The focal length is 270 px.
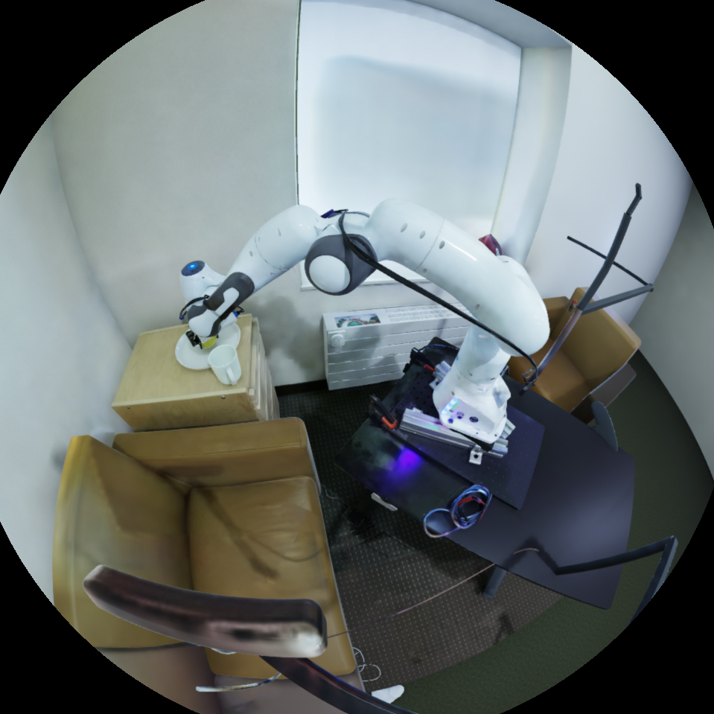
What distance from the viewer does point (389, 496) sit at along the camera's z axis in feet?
1.869

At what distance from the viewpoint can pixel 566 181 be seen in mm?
897

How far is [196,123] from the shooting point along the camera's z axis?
508mm

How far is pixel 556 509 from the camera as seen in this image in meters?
0.515

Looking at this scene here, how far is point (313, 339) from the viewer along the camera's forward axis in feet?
4.390

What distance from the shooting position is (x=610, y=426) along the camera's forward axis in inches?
26.96

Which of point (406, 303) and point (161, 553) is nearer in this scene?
point (161, 553)

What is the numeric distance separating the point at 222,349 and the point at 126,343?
79.1cm

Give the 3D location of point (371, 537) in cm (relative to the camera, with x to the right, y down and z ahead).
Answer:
(7.3, 86.3, 106.8)

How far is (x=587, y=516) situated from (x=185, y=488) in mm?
1333

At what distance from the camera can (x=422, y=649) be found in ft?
2.143

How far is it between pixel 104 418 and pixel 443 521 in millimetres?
1298

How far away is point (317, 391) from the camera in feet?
5.383

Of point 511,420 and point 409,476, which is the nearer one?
point 409,476

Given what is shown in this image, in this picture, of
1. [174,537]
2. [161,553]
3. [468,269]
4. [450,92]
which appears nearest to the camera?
[468,269]

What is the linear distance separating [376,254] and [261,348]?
802 millimetres

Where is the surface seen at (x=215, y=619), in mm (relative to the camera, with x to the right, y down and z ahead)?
(-71, 135, 73)
